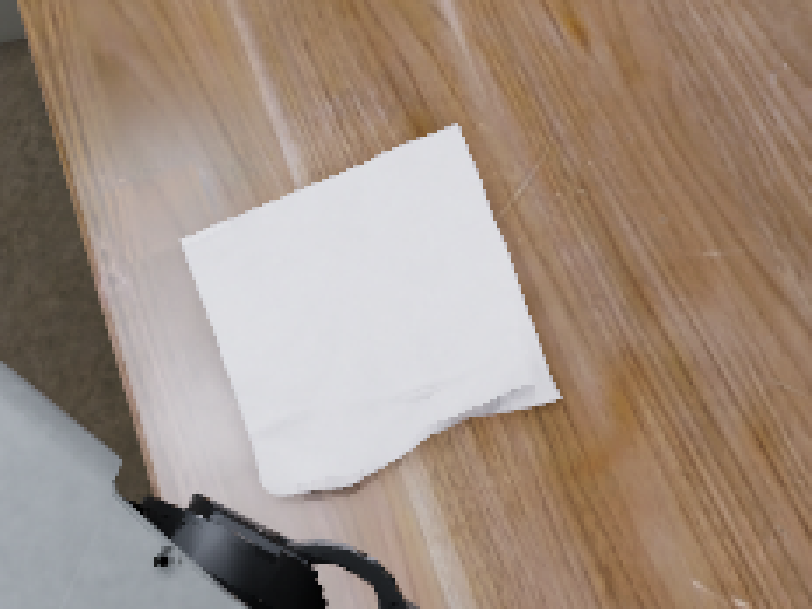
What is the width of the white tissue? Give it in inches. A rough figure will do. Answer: Close to 6 in.
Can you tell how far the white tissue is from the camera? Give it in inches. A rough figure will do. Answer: The camera is 24 in from the white tissue.
